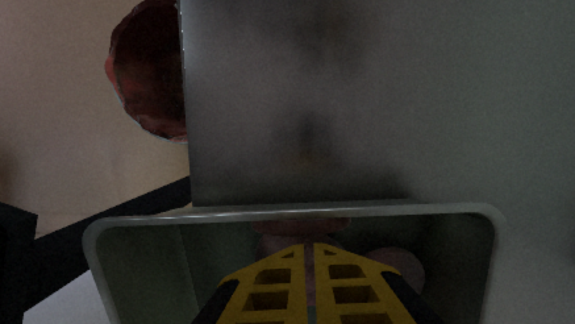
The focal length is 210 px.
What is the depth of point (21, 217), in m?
0.150
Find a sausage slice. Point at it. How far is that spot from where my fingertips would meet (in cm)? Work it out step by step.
Where the fingertips would meet: pixel (308, 251), depth: about 9.4 cm
Sausage slice: pixel (326, 224), depth: about 9.9 cm
Ahead = object depth - fingertip depth = 9.9 - 9.4 = 0.5 cm
Right of the fingertips: about 0.9 cm
Down from the fingertips: about -1.1 cm
Total distance = sqrt(ahead^2 + right^2 + down^2) = sqrt(0.5^2 + 0.9^2 + (-1.1)^2) = 1.5 cm
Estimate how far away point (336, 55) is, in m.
0.133
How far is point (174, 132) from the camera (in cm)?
55.6
